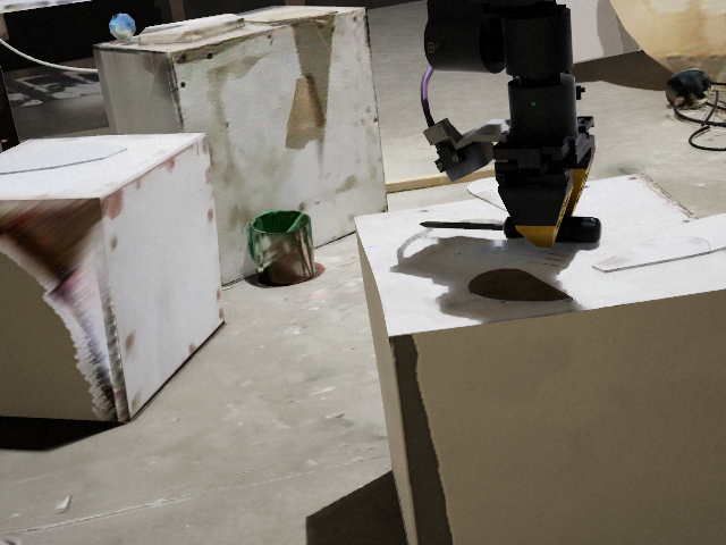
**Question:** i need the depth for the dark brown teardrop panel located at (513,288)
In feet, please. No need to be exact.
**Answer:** 3

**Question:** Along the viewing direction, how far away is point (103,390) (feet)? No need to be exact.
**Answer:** 4

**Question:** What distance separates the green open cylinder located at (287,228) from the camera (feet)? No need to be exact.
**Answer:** 6

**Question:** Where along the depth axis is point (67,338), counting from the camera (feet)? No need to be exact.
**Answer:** 4

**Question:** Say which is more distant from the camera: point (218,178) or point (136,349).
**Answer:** point (218,178)

